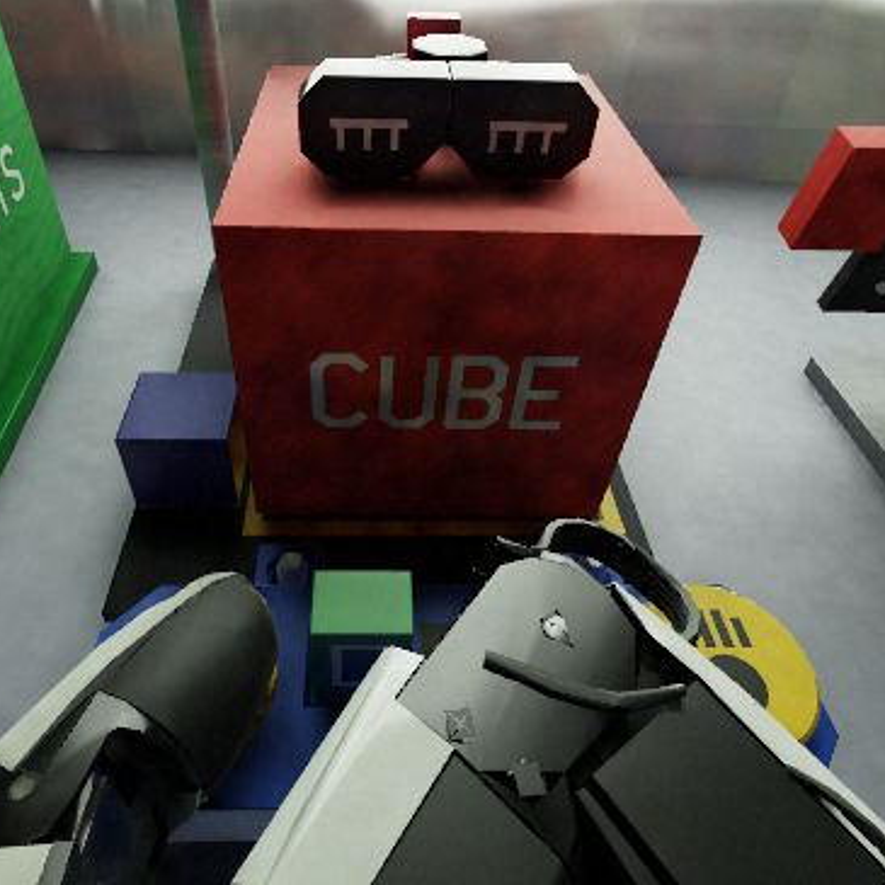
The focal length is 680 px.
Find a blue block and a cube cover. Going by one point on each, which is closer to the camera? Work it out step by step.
Blue block: pixel (170, 447), depth ~ 18.4 cm
Cube cover: pixel (474, 343), depth ~ 15.9 cm
Depths: 15.9 < 18.4
Closer: cube cover
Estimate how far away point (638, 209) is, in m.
0.15
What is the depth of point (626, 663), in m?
0.06
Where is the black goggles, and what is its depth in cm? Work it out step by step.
Position in the image: (377, 134)
Opposite edges: (298, 93), (593, 98)
Size in the image = sqrt((593 - 298)**2 + (98 - 93)**2) = 295 px
Physical size ~ 6.3 cm
Distance from the camera = focal length * physical size / size in the image = 680 * 6.3 / 295 = 14.5 cm
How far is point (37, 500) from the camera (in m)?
0.21
